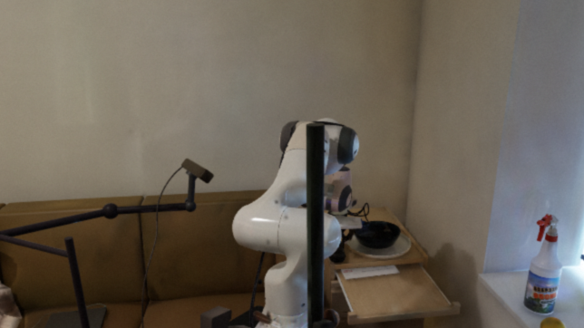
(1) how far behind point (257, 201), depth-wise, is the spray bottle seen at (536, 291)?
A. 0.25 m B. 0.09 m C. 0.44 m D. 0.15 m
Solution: A
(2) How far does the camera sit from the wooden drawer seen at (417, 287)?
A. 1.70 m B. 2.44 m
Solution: A
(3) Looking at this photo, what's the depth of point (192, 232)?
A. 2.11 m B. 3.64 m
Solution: A
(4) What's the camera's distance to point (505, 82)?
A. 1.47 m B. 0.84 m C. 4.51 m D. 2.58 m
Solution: A
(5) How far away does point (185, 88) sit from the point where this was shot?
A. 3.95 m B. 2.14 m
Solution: B
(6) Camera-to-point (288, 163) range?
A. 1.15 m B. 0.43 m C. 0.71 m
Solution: A
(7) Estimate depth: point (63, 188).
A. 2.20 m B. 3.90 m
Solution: A
